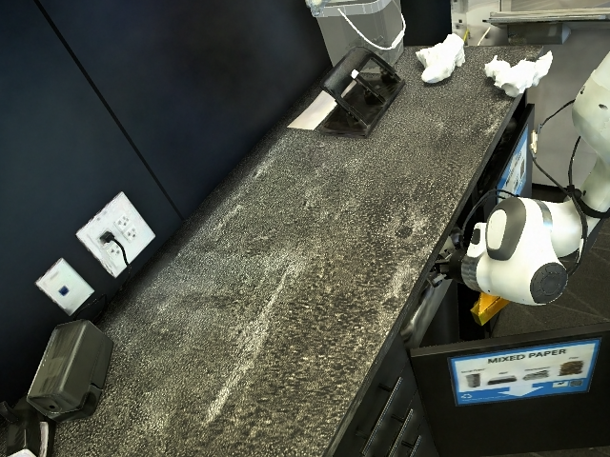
Query: How do the dark grey box at (73, 387) and the white crumpled paper at (438, 57) compare, which is closer to the camera?
Result: Should be the dark grey box.
Query: What's the camera's distance to pixel (477, 221)? No need to be exact.
Result: 1.2 m.
Query: How much distance separates the camera from pixel (448, 58)? No need to be exact.
Result: Close to 1.3 m.
Query: What distance separates pixel (367, 117) from the camera? No need to be exact.
Result: I'd estimate 1.3 m.
Query: How distant is the dark grey box at (73, 387) from the white crumpled paper at (438, 57)? No need to be exact.
Result: Roughly 1.2 m in a straight line.
